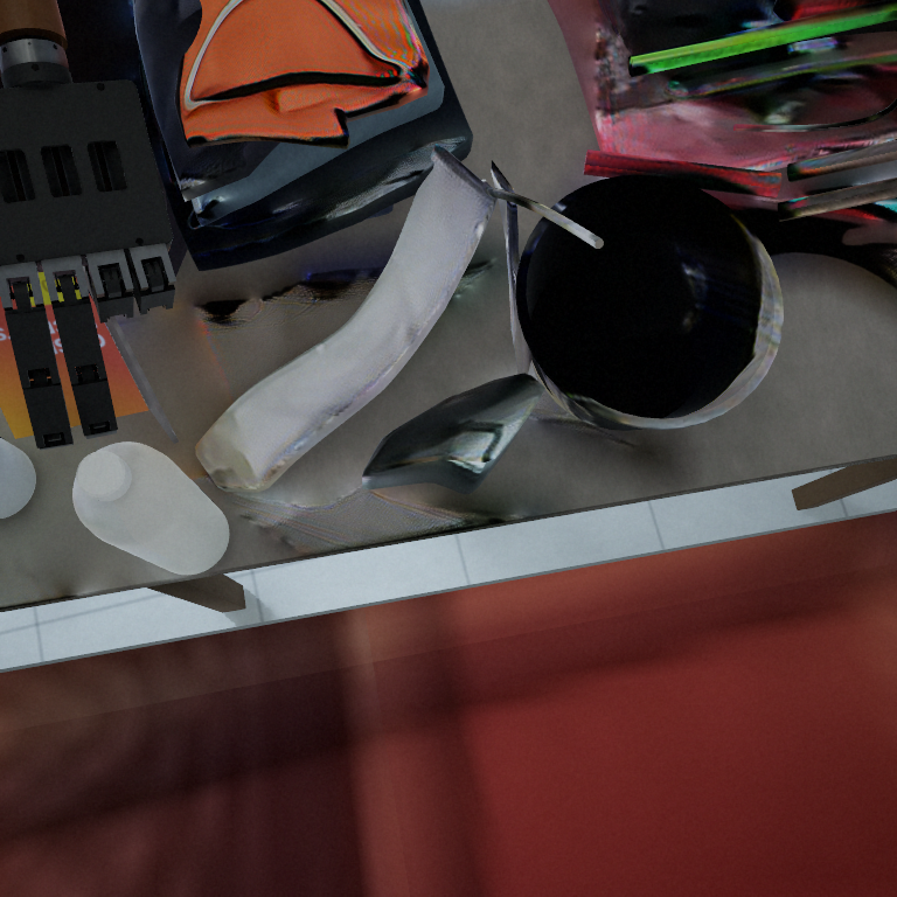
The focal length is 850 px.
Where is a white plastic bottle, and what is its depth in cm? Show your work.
Position in the image: (158, 512)
Opposite edges: (121, 549), (184, 474)
Apparent size = √((184 - 121)² + (549 - 474)²) = 98 px
Actual size ≈ 7.0 cm
Depth = focal length × actual size / apparent size = 850 × 7.0 / 98 = 60.7 cm
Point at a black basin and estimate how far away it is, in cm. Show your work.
Position in the image: (621, 350)
Opposite edges: (516, 306), (782, 298)
Apparent size = √((782 - 516)² + (306 - 298)²) = 266 px
Actual size ≈ 25.7 cm
Depth = focal length × actual size / apparent size = 850 × 25.7 / 266 = 82.1 cm
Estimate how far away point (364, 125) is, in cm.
79.9
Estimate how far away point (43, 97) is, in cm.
58.5
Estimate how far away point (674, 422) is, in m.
0.778
